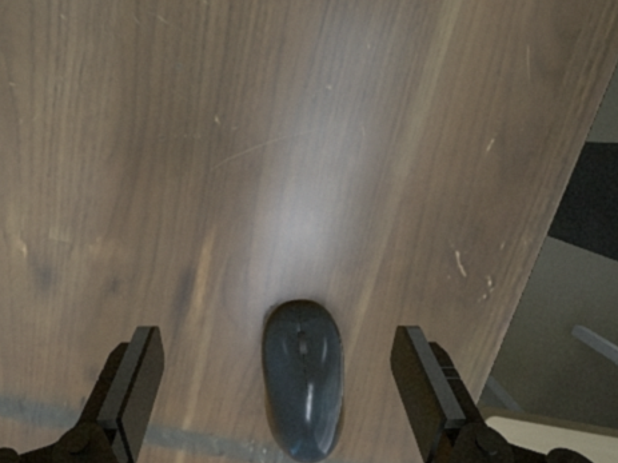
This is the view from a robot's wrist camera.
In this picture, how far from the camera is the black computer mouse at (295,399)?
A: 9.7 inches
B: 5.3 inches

A

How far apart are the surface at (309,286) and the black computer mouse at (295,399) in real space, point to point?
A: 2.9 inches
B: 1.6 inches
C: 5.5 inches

A

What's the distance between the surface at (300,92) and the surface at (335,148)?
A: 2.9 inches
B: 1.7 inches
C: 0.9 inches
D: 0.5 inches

B

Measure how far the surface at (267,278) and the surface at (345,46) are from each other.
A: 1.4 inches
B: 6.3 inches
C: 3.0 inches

B

